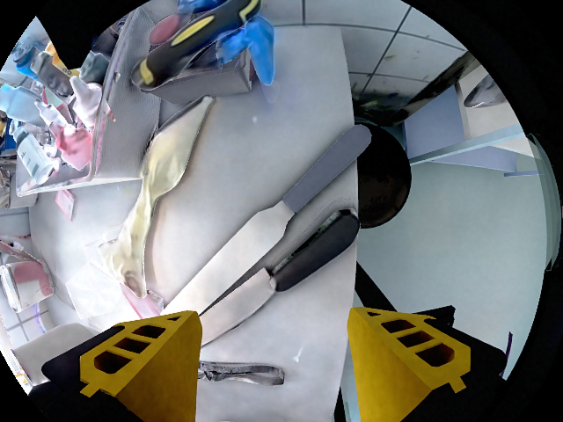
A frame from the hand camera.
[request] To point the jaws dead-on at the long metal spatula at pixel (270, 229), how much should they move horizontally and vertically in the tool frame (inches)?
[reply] 0.1 to the left, 0.7 down
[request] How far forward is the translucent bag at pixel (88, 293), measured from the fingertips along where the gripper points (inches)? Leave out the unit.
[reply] 4.0
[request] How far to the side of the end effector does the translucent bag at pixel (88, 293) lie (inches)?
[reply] 10.7 to the left
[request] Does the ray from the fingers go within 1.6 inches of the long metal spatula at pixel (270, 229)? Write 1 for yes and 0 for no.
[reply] 1
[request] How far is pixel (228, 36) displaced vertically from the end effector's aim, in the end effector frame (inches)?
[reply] 7.4 up
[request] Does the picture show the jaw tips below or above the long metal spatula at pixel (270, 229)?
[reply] below
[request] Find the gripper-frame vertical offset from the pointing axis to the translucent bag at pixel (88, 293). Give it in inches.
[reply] 4.1 down
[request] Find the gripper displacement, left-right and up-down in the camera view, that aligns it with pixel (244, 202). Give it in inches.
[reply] 1.3 to the left, 0.3 up
